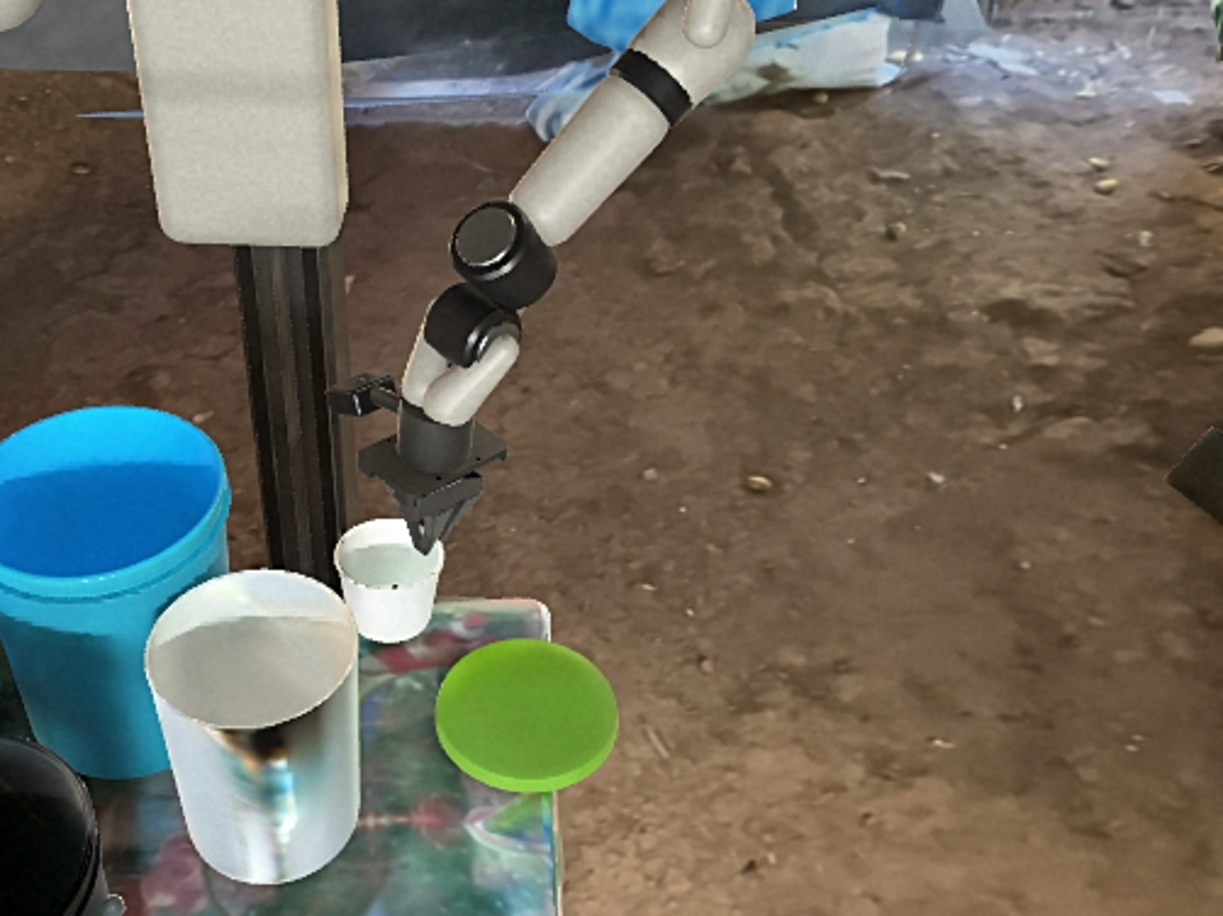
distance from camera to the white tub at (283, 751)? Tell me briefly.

Roughly 88.2 centimetres from the viewpoint.

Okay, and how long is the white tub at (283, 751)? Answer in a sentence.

It's about 20.7 centimetres long.

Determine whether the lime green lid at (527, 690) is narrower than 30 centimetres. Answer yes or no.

yes

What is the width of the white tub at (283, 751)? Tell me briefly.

12.3 centimetres wide.

